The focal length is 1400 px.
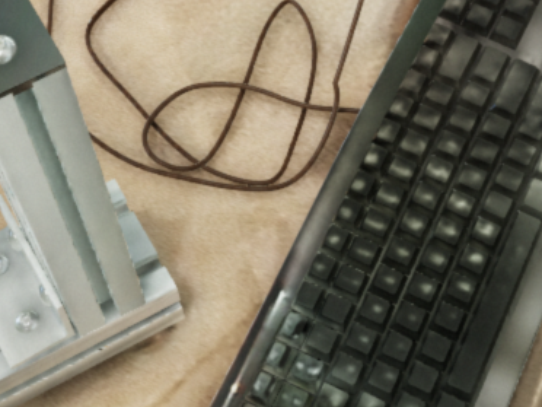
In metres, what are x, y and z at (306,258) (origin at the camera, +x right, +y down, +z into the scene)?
(0.020, 0.031, 0.778)

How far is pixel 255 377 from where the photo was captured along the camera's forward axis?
2.428 ft

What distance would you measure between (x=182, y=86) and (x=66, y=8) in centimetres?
10.1

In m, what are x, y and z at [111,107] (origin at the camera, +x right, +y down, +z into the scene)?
(-0.099, -0.060, 0.864)

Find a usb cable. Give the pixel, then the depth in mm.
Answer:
(171, 142), 844 mm

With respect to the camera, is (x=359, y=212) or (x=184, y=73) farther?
(x=184, y=73)

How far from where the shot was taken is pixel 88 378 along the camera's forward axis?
774 millimetres

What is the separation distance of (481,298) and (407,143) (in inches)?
4.04

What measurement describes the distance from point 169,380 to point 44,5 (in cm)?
27.9

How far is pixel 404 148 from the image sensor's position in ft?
2.651

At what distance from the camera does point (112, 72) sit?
877 millimetres

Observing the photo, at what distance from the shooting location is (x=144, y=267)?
774 mm

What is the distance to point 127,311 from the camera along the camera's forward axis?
748 mm

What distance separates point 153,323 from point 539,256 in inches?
8.70

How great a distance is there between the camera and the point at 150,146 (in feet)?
2.783

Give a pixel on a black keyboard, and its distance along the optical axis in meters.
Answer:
(343,362), 0.744 meters

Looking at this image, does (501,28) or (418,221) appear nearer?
(418,221)

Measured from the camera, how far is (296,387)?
74.3 centimetres

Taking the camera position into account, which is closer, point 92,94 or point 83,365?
point 83,365
